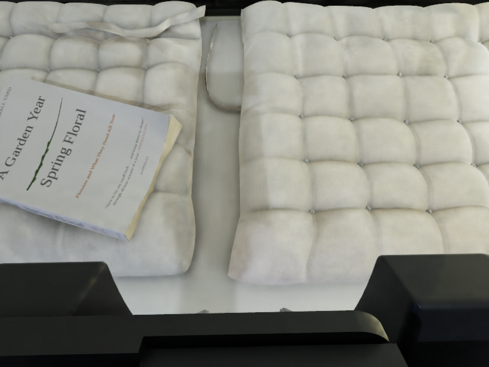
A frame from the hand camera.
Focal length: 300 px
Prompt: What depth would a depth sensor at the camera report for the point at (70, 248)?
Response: 32 cm

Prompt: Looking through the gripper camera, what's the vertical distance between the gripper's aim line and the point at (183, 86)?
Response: Up: 6 cm

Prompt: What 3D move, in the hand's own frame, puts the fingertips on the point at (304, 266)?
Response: Right: 6 cm, down: 9 cm, forward: 14 cm

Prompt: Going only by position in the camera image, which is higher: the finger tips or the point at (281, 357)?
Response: The finger tips

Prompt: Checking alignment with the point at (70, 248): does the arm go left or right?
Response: Left

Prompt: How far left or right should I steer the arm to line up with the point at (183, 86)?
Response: Left: 8 cm

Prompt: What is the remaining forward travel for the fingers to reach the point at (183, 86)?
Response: 31 cm

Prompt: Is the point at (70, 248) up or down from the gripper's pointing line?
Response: Down

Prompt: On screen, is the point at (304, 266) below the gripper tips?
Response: No

